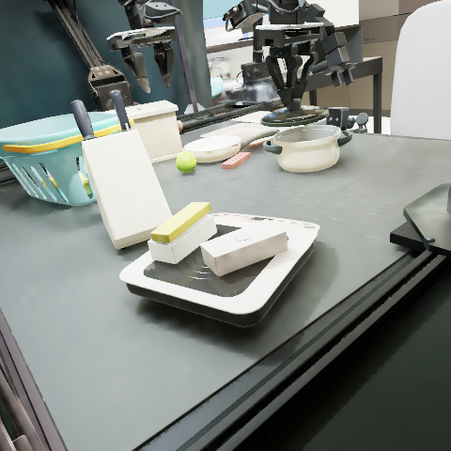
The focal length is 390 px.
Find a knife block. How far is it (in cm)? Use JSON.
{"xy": [123, 212], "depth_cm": 47.0}
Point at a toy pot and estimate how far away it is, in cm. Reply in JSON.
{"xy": [316, 150], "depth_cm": 62.9}
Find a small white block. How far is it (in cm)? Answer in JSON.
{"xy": [176, 248], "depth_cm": 36.6}
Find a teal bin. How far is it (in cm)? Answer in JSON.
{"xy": [24, 141], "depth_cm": 58.0}
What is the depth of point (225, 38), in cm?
166.4
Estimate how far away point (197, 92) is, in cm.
135.6
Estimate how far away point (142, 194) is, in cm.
48.1
